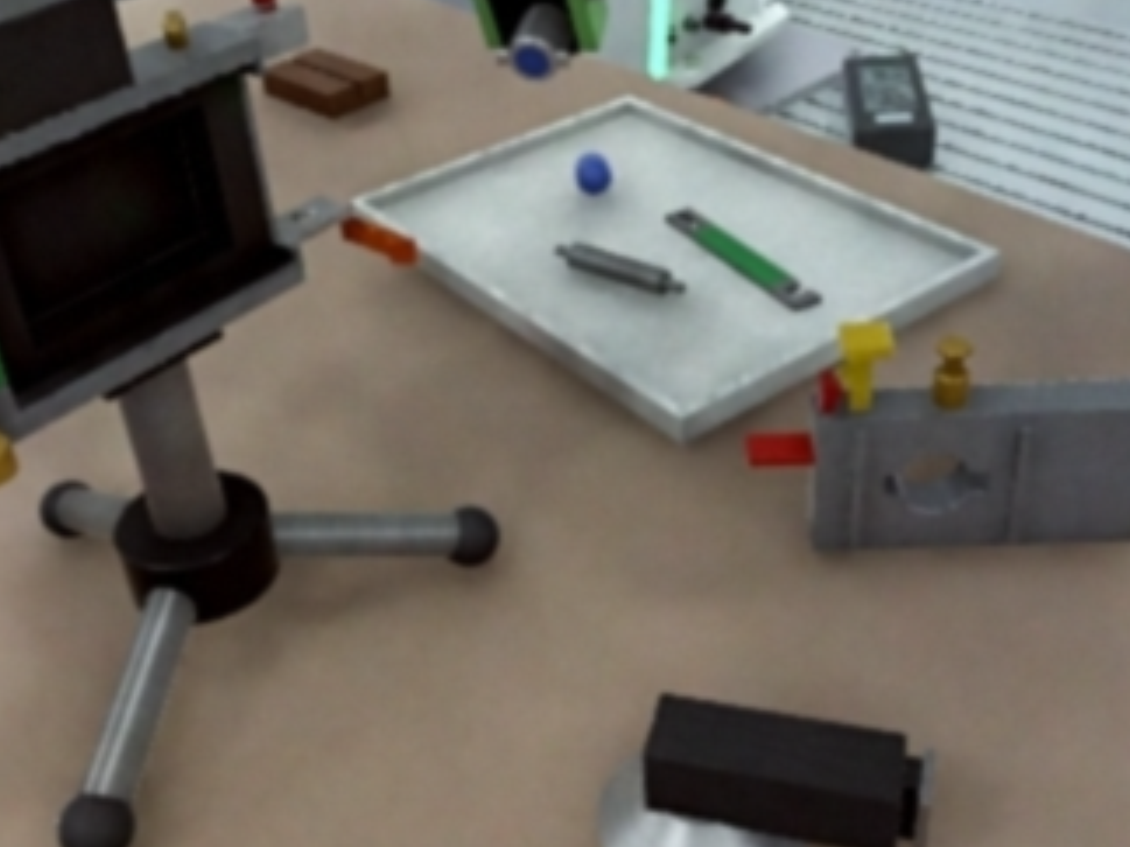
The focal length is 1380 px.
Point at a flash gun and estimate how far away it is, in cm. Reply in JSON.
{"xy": [676, 817], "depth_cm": 36.0}
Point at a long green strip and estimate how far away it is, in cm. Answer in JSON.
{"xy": [764, 278], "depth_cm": 59.6}
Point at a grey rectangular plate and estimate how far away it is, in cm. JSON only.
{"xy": [1054, 463], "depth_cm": 43.5}
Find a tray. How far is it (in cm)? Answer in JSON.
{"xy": [900, 271], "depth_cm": 59.9}
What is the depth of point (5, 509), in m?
0.520
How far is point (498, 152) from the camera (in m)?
0.723
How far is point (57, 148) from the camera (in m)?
0.346
